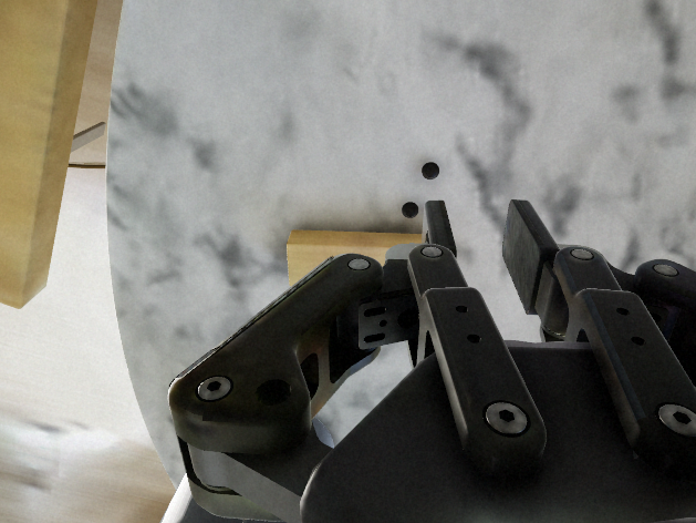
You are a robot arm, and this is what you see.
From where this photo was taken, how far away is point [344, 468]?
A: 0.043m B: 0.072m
B

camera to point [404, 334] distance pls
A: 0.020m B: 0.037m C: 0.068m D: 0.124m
D

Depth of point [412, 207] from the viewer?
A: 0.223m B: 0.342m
A

